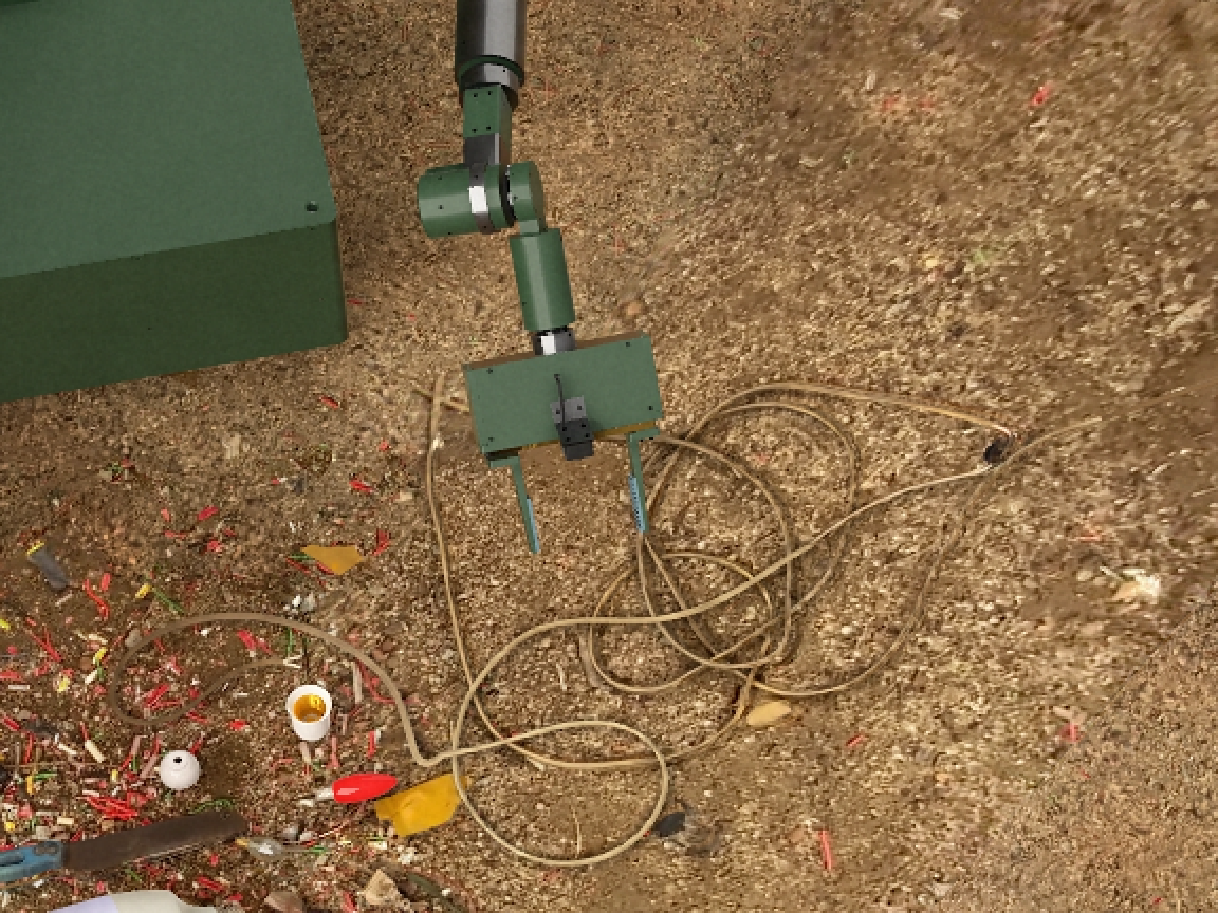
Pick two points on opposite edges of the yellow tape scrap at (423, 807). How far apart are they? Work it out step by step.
True size ~ 6.4 cm
Edges: (390, 820), (458, 794)
Size in the image = sqrt((458 - 390)**2 + (820 - 794)**2) = 73 px
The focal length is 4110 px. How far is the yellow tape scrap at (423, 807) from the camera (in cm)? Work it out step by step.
Distance from the camera = focal length * true size / size in the image = 4110 * 6.4 / 73 = 360.3 cm
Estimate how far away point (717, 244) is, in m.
3.941
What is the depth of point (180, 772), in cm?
359.3
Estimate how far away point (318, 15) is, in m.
4.078
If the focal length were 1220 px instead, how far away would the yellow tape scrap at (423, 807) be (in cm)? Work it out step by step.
Distance from the camera = focal length * true size / size in the image = 1220 * 6.4 / 73 = 107.0 cm
